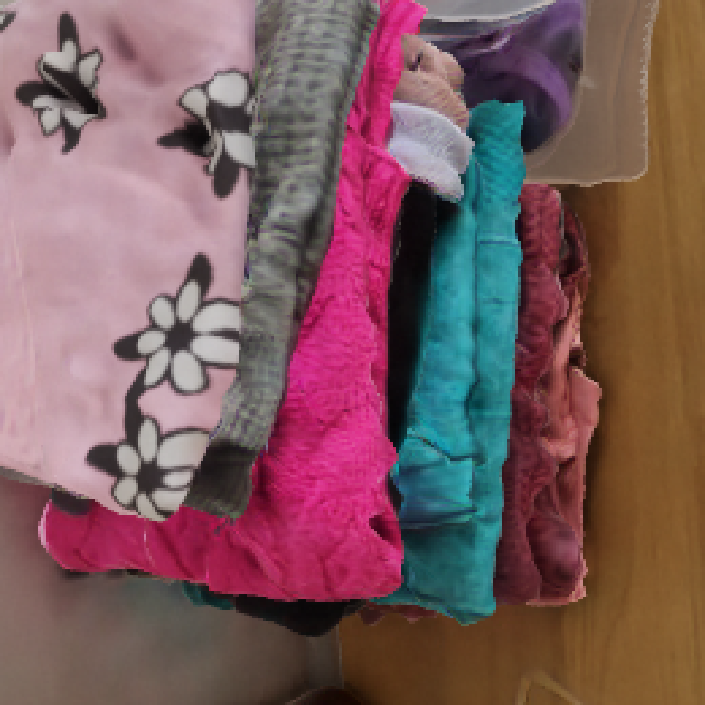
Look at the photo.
Find the real distance, not the image one, between the surface at (x=508, y=375) and the surface at (x=150, y=166).
[A] 0.132 meters
[B] 0.065 meters
[A]
Does the surface at (x=264, y=147) appear closer to the camera than the surface at (x=508, y=375) in this picture?
[A] Yes
[B] No
[A]
Determine the distance from the surface at (x=207, y=131) to the surface at (x=264, y=147).
[A] 0.009 meters
[B] 0.020 meters
[C] 0.042 meters
[B]
What's the depth to the surface at (x=117, y=543)?
[A] 1.020 meters
[B] 0.510 meters
[C] 2.039 meters
[D] 0.255 meters
[D]
